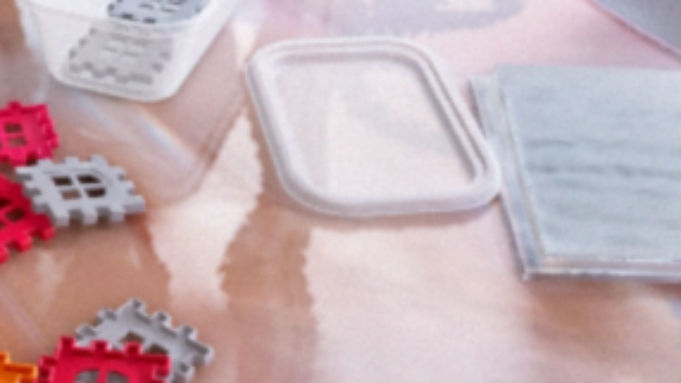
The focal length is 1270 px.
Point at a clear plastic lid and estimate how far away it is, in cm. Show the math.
Pixel: (384, 105)
Opposite edges: (264, 130), (473, 119)
Span in pixels = √((473 − 264)² + (130 − 119)²) = 209 px
Actual span ≈ 11.2 cm
Distance from the camera = focal length × actual span ÷ span in pixels = 1270 × 11.2 ÷ 209 = 68.1 cm
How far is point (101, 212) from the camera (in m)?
0.611
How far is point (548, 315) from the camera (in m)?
0.575
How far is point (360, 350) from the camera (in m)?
0.555
